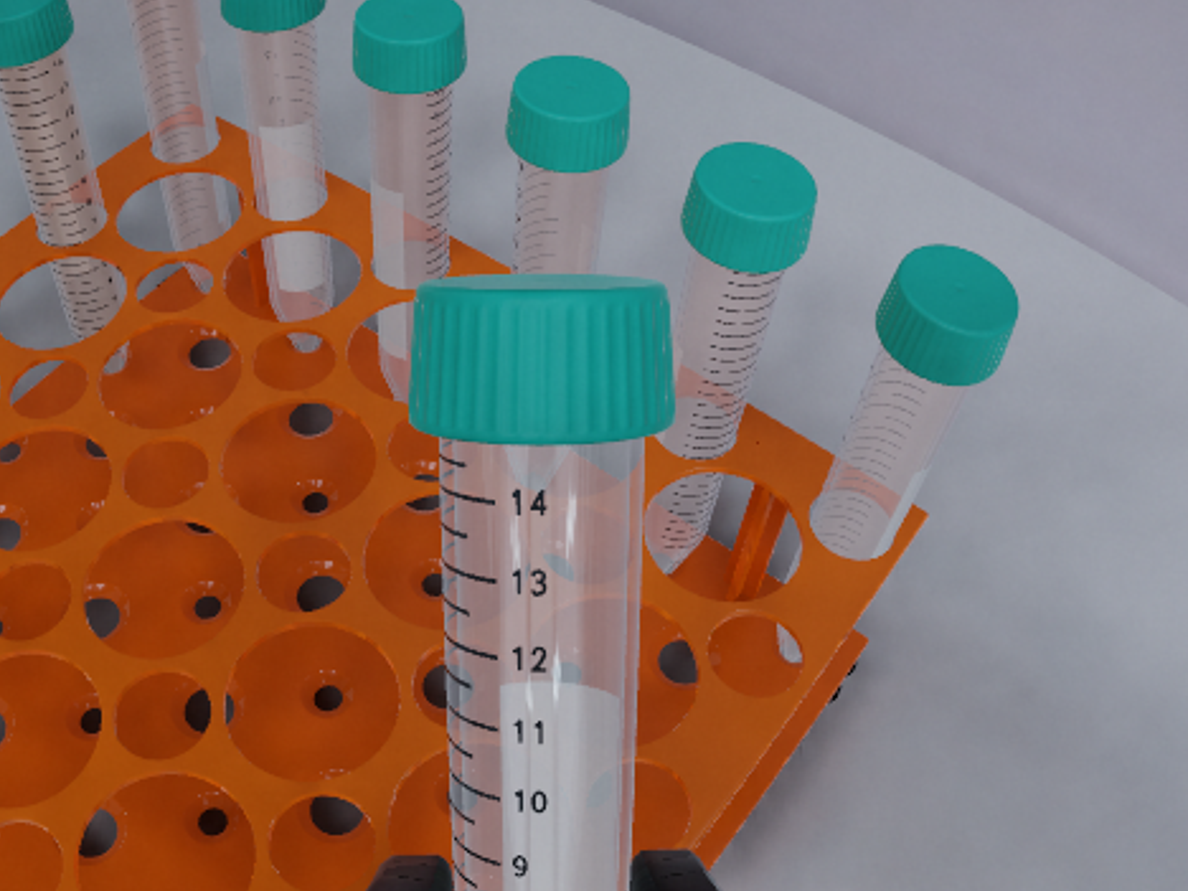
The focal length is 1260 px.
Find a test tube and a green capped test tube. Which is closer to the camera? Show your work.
Test tube: at (544, 691), depth: about 9.8 cm
Green capped test tube: at (36, 115), depth: about 22.8 cm
Comparison: 9.8 < 22.8
Closer to the camera: test tube
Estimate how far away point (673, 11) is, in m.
0.421
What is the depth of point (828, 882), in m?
0.255
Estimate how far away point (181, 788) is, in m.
0.248
